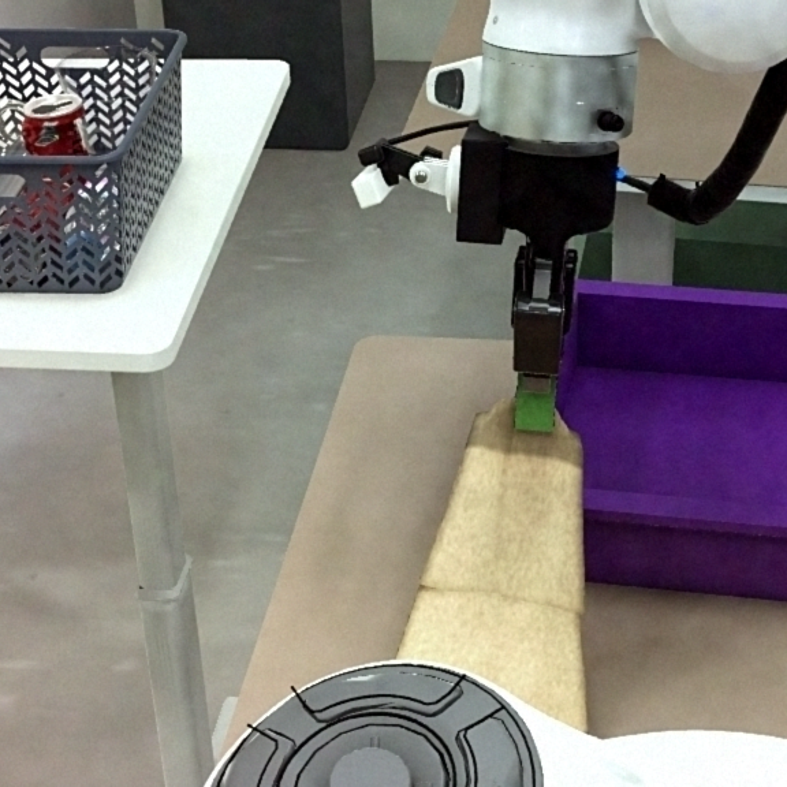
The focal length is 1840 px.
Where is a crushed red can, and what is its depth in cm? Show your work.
Position in the image: (55, 114)
Edge pixels: (22, 125), (77, 125)
Apparent size = 77 − 22 = 55 px
True size ≈ 5.0 cm
Distance from the camera = focal length × true size / apparent size = 1840 × 5.0 / 55 = 167.3 cm
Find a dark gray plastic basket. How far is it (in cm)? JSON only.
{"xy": [163, 103], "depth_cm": 164.5}
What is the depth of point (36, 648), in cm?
249.2
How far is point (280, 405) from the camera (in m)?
3.02
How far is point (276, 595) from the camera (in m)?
1.18
